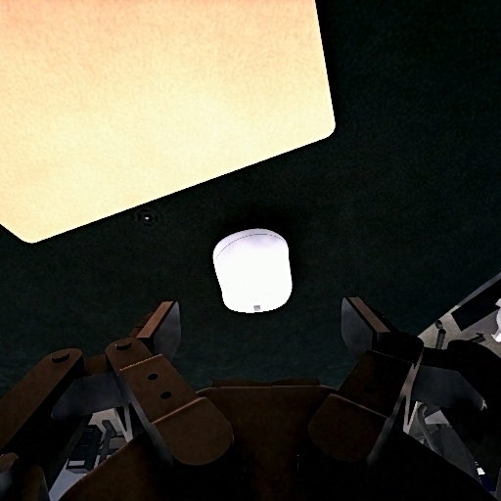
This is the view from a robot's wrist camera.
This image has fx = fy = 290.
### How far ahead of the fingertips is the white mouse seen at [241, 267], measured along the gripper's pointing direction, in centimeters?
5.8 cm.

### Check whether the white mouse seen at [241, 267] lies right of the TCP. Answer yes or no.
No.

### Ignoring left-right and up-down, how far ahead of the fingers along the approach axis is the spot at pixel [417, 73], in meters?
0.022 m.

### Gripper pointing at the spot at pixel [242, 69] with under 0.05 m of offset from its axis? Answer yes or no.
No.

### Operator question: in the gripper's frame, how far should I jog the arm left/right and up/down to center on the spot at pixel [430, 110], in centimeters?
Right: 9.2 cm / up: 10.4 cm.

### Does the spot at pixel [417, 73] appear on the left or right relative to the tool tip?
Right.

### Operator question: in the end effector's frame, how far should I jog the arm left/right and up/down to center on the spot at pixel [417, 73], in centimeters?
Right: 7.8 cm / up: 11.9 cm.

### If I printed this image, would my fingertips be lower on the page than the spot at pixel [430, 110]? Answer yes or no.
Yes.

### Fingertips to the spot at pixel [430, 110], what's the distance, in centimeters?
14.3 cm.

